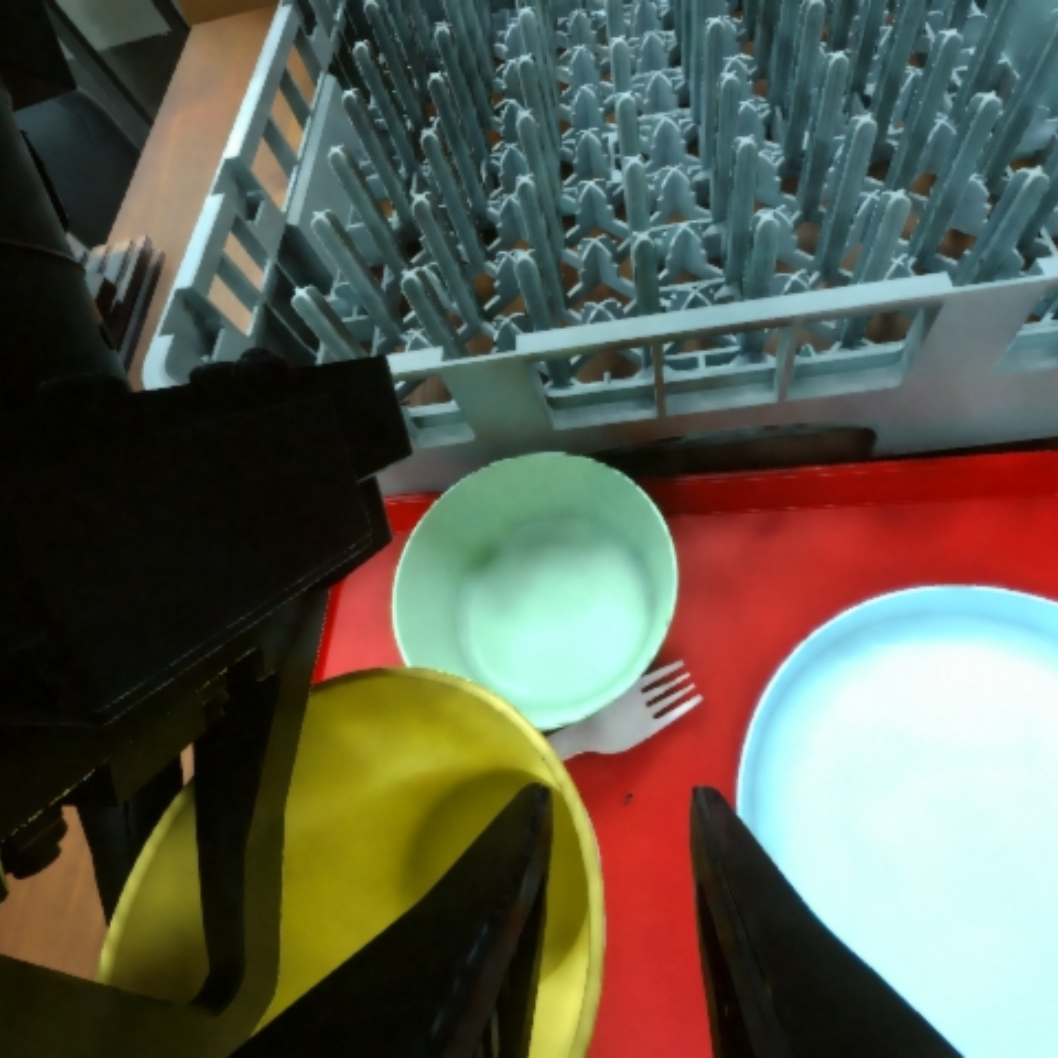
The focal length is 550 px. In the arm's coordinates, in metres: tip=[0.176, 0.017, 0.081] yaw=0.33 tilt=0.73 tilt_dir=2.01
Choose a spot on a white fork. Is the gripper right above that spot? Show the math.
White fork: pixel (598, 732)
Going straight down, the gripper lands at: (661, 792)
Gap right in the picture ~ -0.027 m
Gap up in the picture ~ 0.023 m
Picture right, in the arm's axes = (cos(yaw), sin(yaw)) = (cos(0.33), sin(0.33)) = (0.946, 0.324)
Picture up, in the arm's axes = (-sin(yaw), cos(yaw)) = (-0.324, 0.946)
Move = gap right * picture right + gap up * picture up = -0.027 * (0.946, 0.324) + 0.023 * (-0.324, 0.946) = (-0.033, 0.013) m
Target = tip + move = (0.176, 0.017) + (-0.033, 0.013) = (0.143, 0.030) m
Length of the move = sqrt((-0.033)**2 + 0.013**2) = 0.035 m
Lined up (within 0.02 m)? 0.035 >= 0.02, so no
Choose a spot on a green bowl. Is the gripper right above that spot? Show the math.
Green bowl: pixel (574, 578)
Going straight down, the gripper lands at: (661, 792)
Gap right in the picture ~ -0.040 m
Gap up in the picture ~ 0.095 m
Picture right, in the arm's axes = (cos(yaw), sin(yaw)) = (cos(0.33), sin(0.33)) = (0.946, 0.324)
Picture up, in the arm's axes = (-sin(yaw), cos(yaw)) = (-0.324, 0.946)
Move = gap right * picture right + gap up * picture up = -0.040 * (0.946, 0.324) + 0.095 * (-0.324, 0.946) = (-0.069, 0.077) m
Target = tip + move = (0.176, 0.017) + (-0.069, 0.077) = (0.107, 0.094) m
Length of the move = sqrt((-0.069)**2 + 0.077**2) = 0.103 m
Lined up (within 0.02 m)? 0.103 >= 0.02, so no
